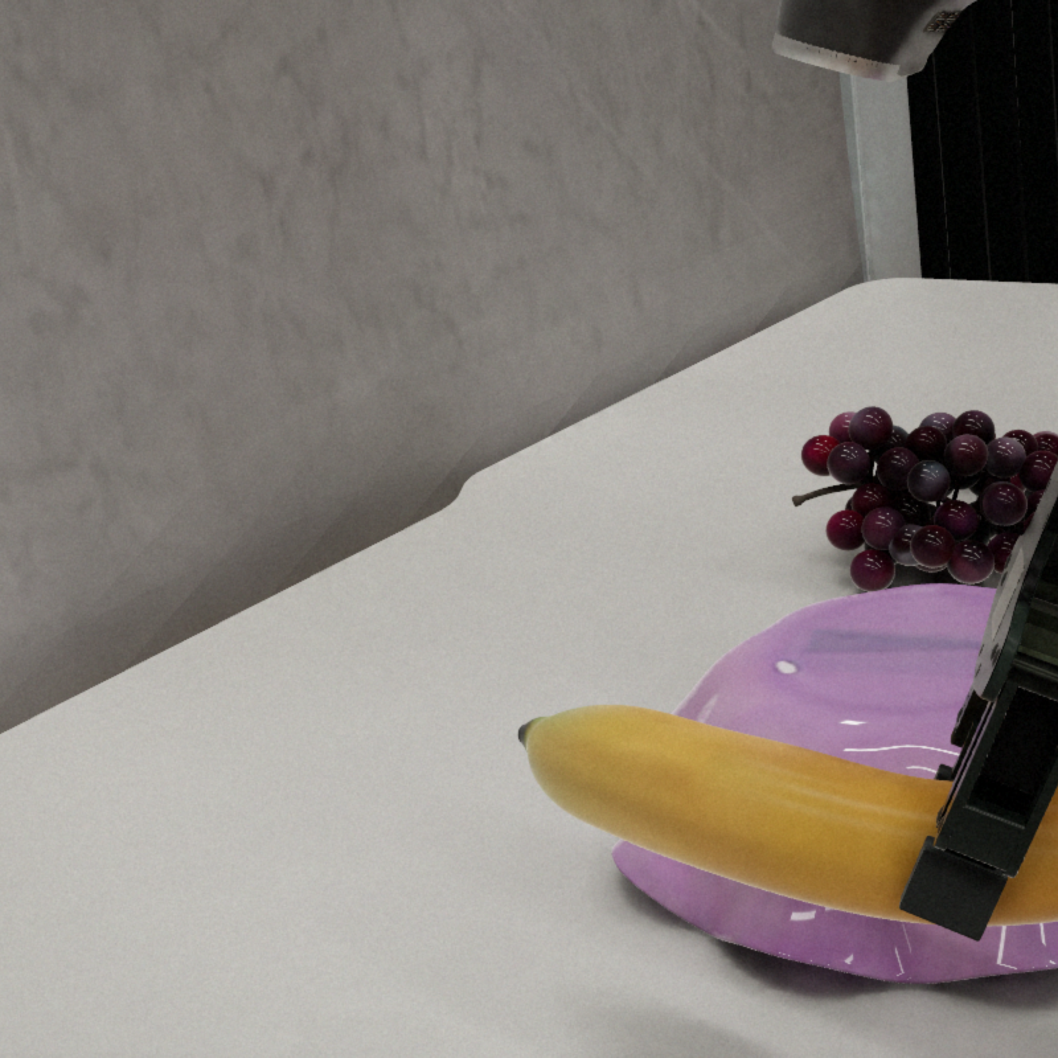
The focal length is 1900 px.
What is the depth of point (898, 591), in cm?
68.1
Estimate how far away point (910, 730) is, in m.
0.59
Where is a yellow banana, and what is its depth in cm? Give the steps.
Pixel: (864, 836)
Opposite edges: (715, 874), (748, 735)
Span in pixels = √((748 − 715)² + (874 − 735)²) = 143 px
Real span ≈ 3.7 cm
Depth = focal length × real span ÷ span in pixels = 1900 × 3.7 ÷ 143 = 49.2 cm
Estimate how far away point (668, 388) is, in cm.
116.7
